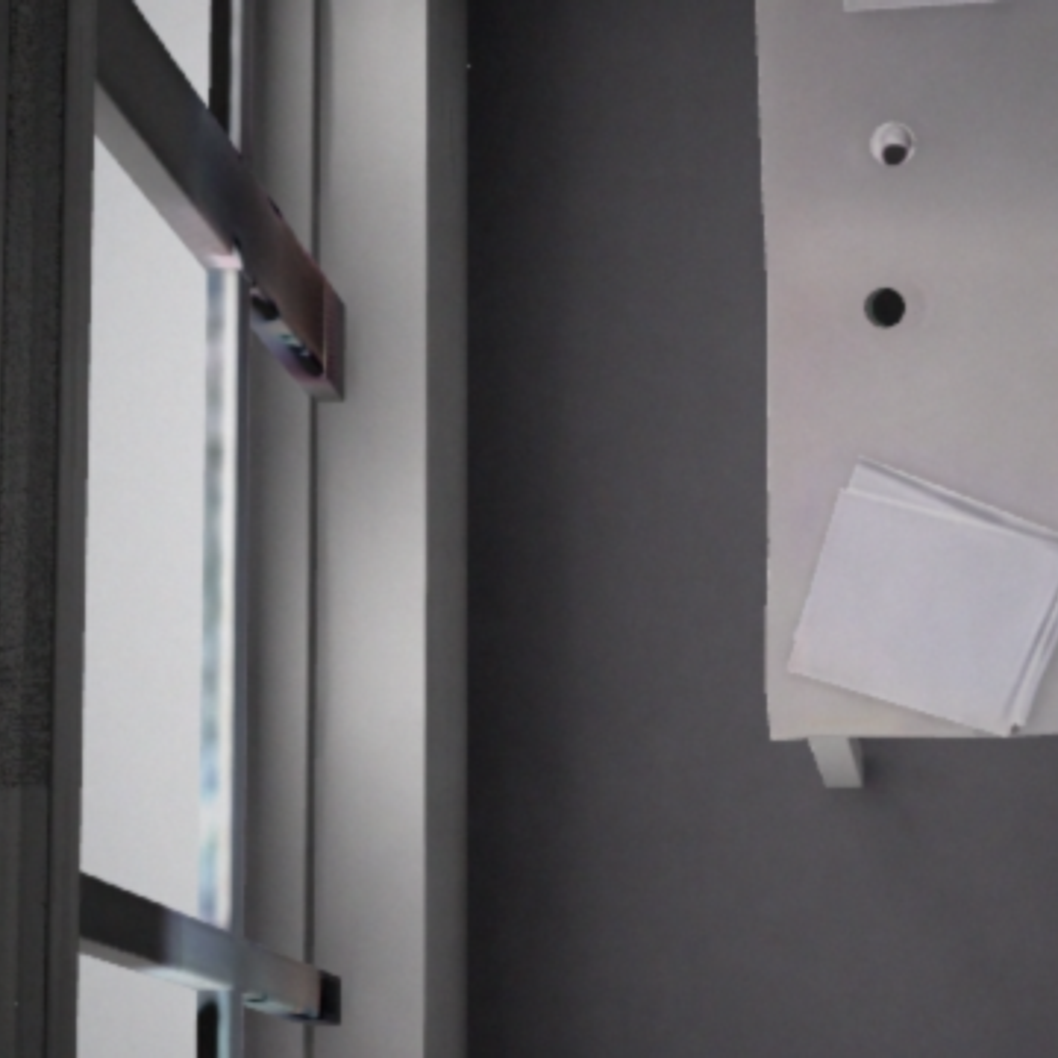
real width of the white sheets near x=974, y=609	0.9 ft
